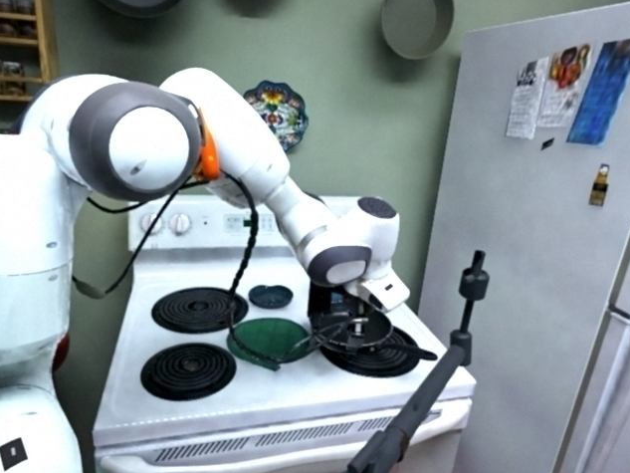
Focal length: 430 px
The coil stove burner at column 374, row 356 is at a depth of 96.9 centimeters.
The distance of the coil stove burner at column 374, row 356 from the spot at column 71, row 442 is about 67.6 centimeters.
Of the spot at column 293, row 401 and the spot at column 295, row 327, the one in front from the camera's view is the spot at column 293, row 401.
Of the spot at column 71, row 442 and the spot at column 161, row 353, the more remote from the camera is the spot at column 161, row 353.
